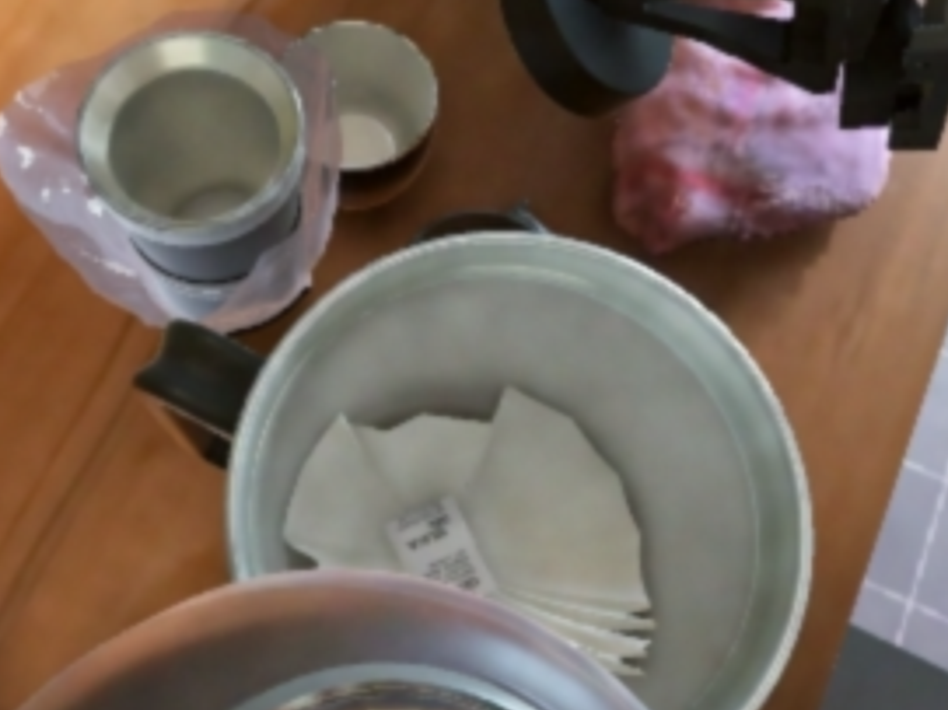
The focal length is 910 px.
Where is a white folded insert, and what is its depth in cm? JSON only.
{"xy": [512, 470], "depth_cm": 35.4}
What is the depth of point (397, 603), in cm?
12.8
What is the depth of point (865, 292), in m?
0.43
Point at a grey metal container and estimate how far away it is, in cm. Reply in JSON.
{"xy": [376, 368], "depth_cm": 29.4}
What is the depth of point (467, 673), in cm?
12.1
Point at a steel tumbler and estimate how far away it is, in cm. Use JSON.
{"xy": [152, 176], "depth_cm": 33.0}
